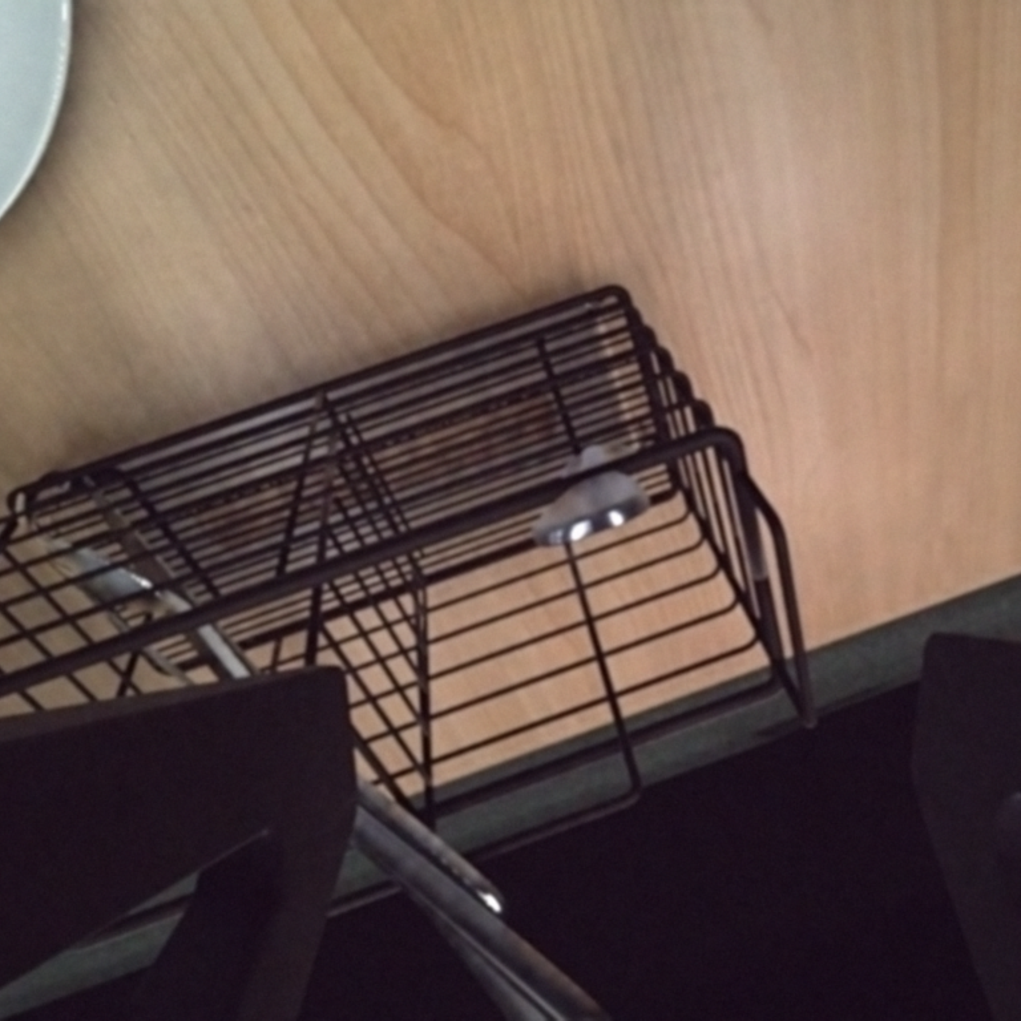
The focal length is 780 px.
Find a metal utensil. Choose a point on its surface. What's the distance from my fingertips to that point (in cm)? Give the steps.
Where the fingertips would meet: pixel (633, 719), depth ≈ 6.8 cm
Metal utensil: pixel (586, 501), depth ≈ 10.5 cm
Forward = object depth - fingertip depth = 10.5 - 6.8 = 3.7 cm
Right of the fingertips ≈ -0.6 cm
Down from the fingertips ≈ -1.9 cm
Straight-line distance = sqrt(forward^2 + right^2 + down^2) = sqrt(3.7^2 + (-0.6)^2 + (-1.9)^2) = 4.2 cm
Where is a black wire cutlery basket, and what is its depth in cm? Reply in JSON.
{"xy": [511, 504], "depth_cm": 15.6}
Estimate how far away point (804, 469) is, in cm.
33.3
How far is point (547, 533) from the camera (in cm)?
9.7
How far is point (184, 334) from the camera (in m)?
0.25
